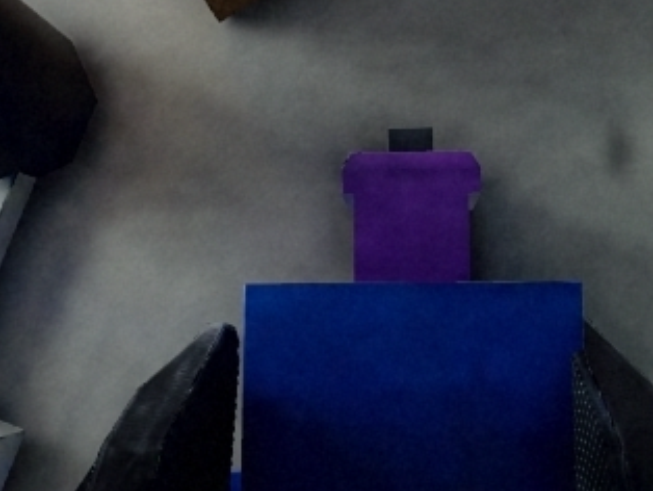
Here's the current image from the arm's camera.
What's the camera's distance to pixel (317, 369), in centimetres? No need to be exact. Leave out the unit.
10
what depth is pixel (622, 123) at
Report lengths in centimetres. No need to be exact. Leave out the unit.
14
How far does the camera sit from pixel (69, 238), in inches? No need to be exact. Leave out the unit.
6
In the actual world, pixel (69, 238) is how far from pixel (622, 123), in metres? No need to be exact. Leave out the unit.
0.10
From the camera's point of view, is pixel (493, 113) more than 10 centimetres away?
yes
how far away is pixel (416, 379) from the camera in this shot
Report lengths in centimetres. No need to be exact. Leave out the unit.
10
